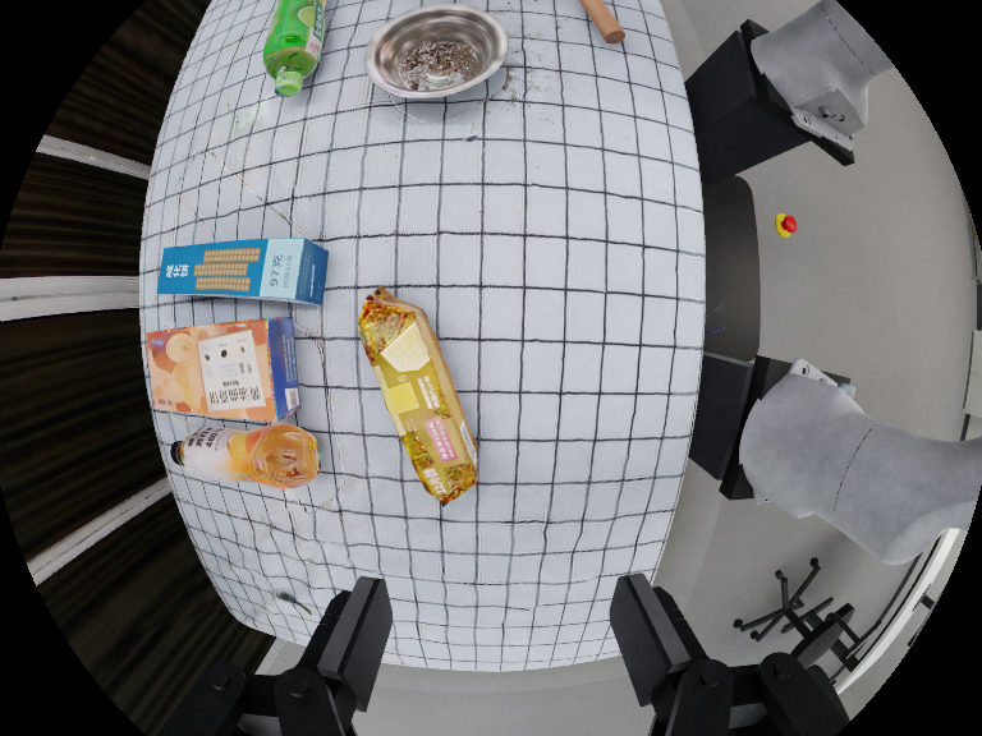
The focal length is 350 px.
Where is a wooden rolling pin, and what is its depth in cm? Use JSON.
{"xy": [605, 21], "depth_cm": 22.5}
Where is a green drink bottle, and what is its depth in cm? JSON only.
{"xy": [306, 36], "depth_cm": 20.1}
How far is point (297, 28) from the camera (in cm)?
19.2
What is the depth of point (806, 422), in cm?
23.8
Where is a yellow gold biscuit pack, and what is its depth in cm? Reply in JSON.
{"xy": [431, 450], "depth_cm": 27.1}
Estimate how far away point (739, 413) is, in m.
0.33
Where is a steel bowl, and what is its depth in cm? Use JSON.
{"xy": [481, 30], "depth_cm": 22.3}
